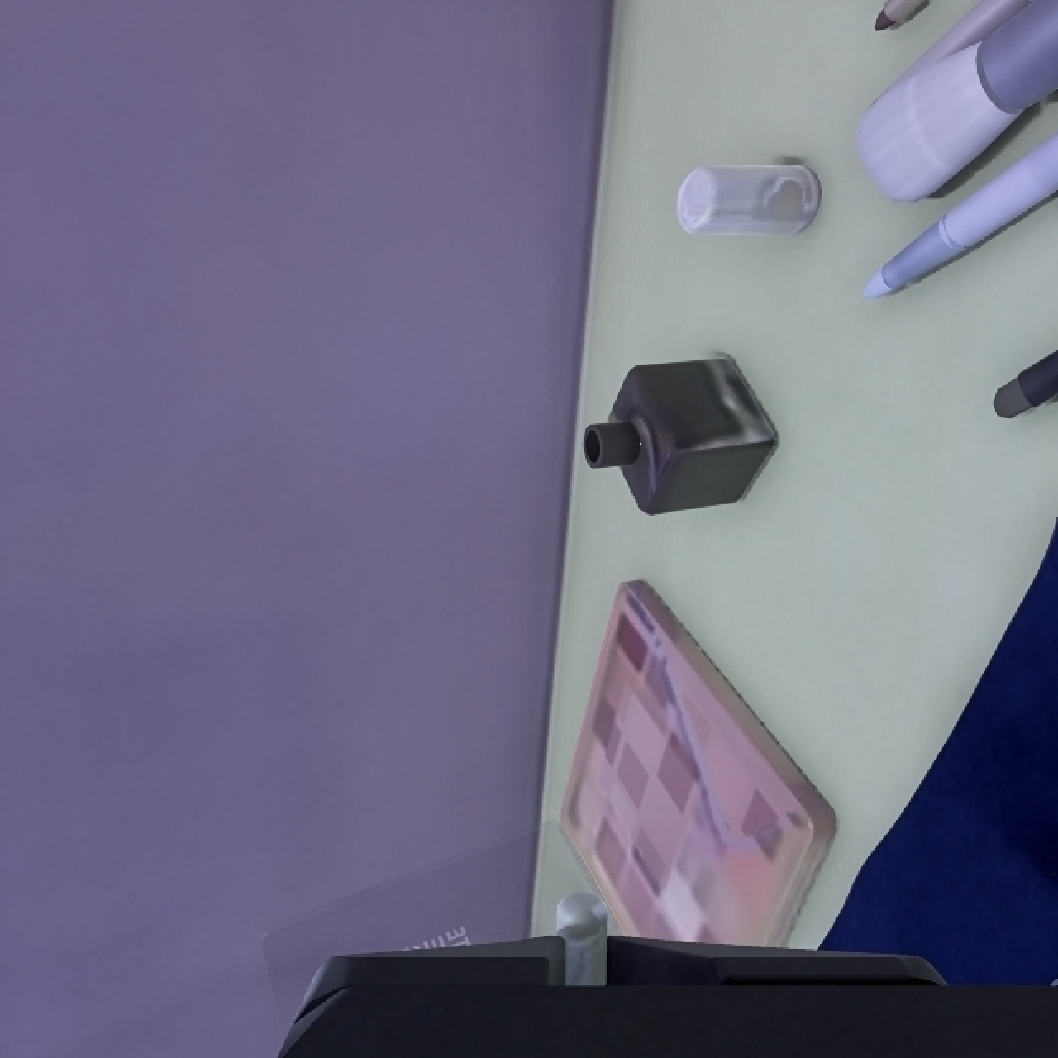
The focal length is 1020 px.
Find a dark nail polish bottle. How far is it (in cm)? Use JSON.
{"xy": [691, 422], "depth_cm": 25.3}
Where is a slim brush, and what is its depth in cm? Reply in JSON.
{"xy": [1030, 381], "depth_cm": 18.3}
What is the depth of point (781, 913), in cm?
26.4
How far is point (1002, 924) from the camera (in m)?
0.197
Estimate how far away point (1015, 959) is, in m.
0.194
